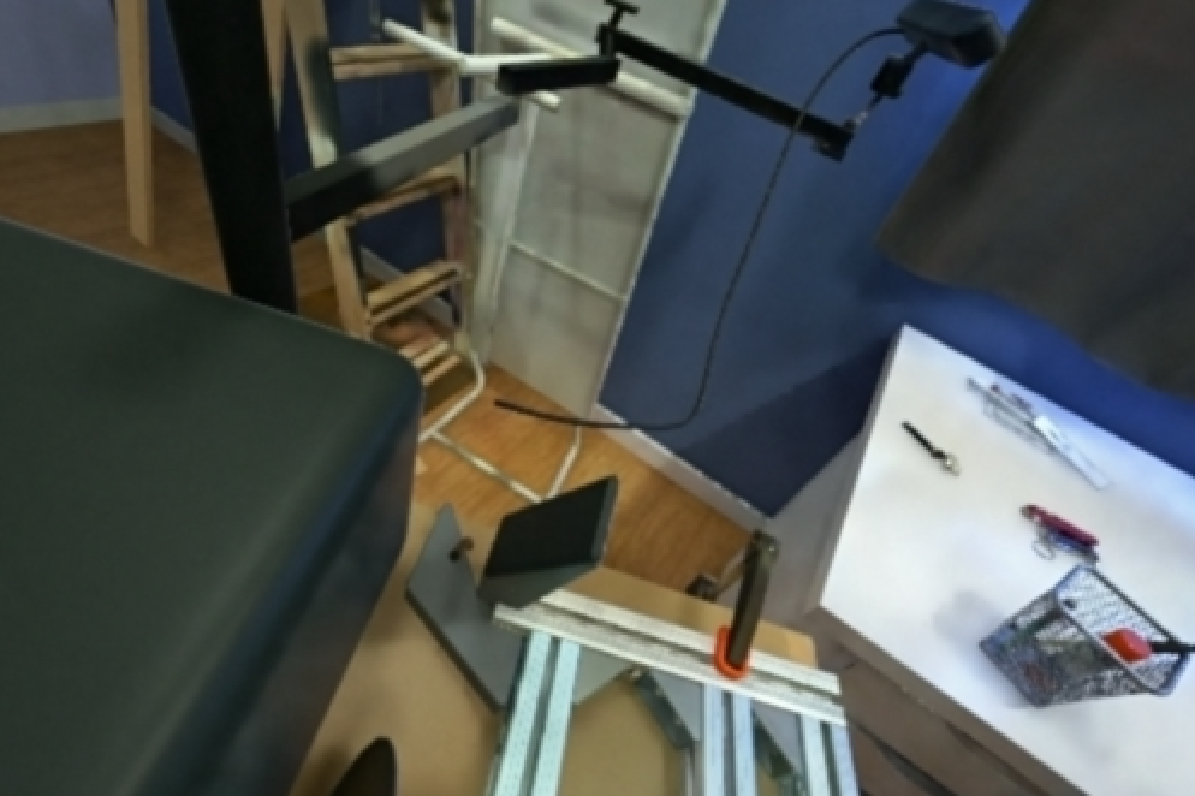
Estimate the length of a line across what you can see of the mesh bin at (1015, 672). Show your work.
Real span ≈ 13.9 cm
Edge pixels: (1032, 706), (1141, 606)
Apparent span = √((1141 - 1032)² + (706 - 606)²) = 148 px
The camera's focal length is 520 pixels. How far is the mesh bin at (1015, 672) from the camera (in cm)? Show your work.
Distance = focal length × real span / apparent span = 520 × 13.9 / 148 = 48.8 cm
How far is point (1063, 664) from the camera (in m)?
0.488
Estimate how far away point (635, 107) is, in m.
0.914
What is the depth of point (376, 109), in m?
1.489
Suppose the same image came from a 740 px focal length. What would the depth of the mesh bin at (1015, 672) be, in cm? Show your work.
Distance = focal length × real span / apparent span = 740 × 13.9 / 148 = 69.5 cm
